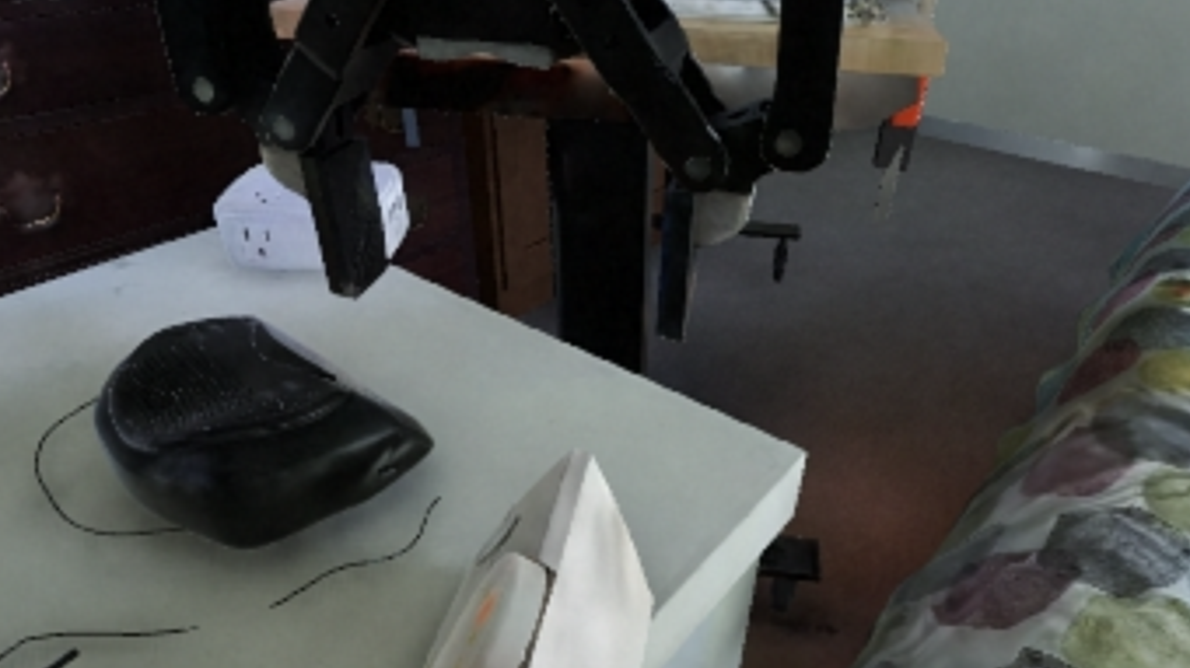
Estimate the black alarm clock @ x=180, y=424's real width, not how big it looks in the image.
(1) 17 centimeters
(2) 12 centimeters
2
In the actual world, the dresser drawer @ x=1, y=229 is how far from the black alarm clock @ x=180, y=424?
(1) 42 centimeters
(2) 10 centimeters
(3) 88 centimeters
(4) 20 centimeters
3
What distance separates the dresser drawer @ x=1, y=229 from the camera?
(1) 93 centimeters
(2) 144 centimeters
1
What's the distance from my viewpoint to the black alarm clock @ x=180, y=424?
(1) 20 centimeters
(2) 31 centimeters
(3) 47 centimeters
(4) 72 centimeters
2
